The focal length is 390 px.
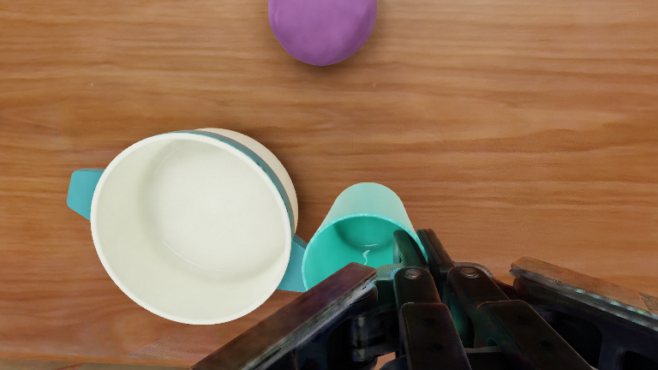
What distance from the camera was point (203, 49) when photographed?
0.878 feet

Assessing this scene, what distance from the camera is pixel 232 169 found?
0.285 metres

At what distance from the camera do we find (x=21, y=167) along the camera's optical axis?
0.981 ft

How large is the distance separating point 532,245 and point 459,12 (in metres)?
0.172

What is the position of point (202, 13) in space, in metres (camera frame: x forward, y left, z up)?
(0.262, 0.084, 0.115)

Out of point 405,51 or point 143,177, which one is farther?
point 143,177

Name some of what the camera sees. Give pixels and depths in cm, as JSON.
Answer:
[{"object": "white pot", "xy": [196, 256], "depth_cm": 30.5}]

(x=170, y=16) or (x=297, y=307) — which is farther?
(x=170, y=16)

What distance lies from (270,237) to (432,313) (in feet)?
0.707

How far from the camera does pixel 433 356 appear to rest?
0.260 ft

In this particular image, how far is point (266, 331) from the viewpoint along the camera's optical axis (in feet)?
0.296

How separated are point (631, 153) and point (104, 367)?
1.580 ft

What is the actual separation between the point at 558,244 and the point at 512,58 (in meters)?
0.138

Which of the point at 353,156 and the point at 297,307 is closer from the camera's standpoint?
the point at 297,307

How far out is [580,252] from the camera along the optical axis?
0.287 metres

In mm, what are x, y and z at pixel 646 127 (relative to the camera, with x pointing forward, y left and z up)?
(262, -212, 39)

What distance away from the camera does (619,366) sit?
0.326 feet

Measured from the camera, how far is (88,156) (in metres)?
0.293
